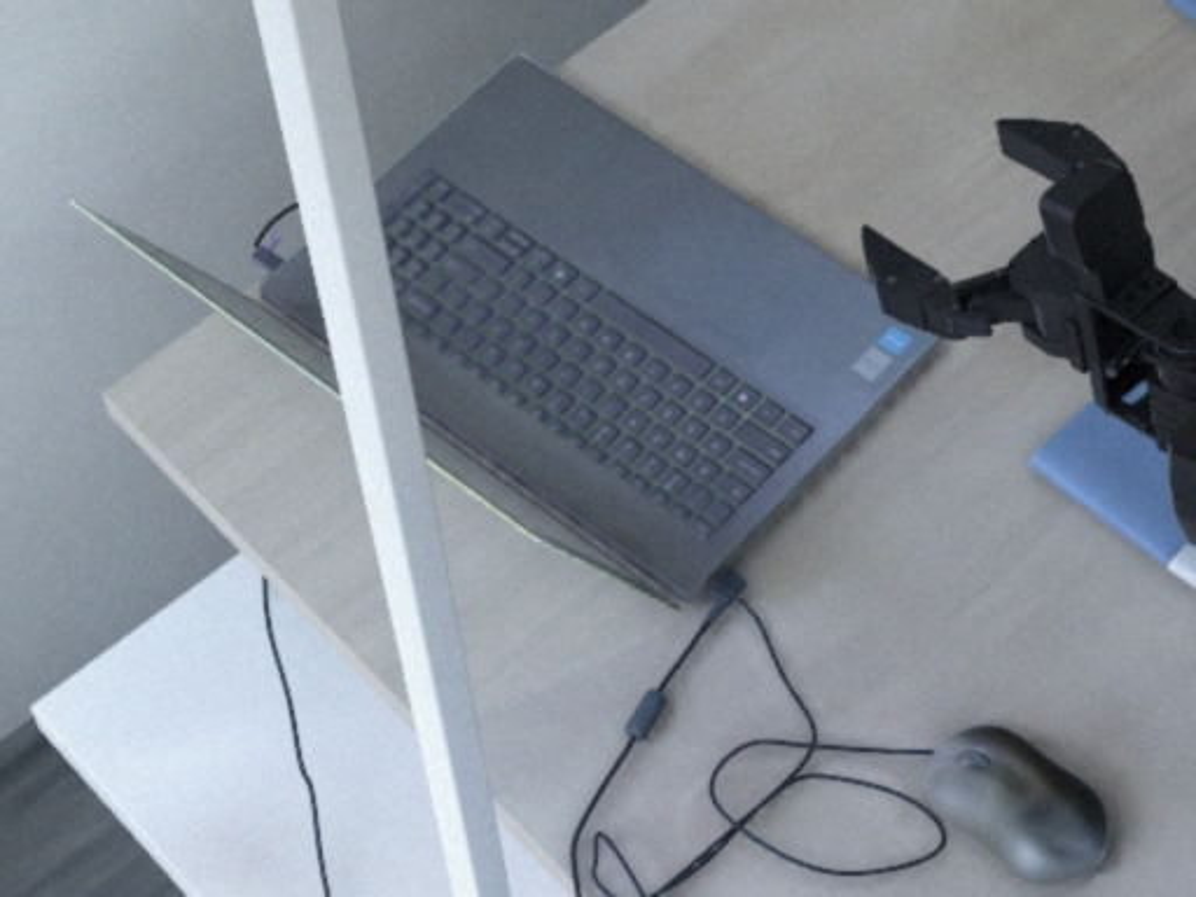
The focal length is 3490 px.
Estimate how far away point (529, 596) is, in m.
2.117
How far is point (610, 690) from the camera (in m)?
2.079
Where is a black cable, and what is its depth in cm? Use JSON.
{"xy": [636, 725], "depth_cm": 204.9}
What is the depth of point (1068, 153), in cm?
207.9
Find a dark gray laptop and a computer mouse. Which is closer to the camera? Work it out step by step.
Dark gray laptop: pixel (694, 309), depth ≈ 220.2 cm
Computer mouse: pixel (986, 776), depth ≈ 199.9 cm
Depths: 199.9 < 220.2
Answer: computer mouse
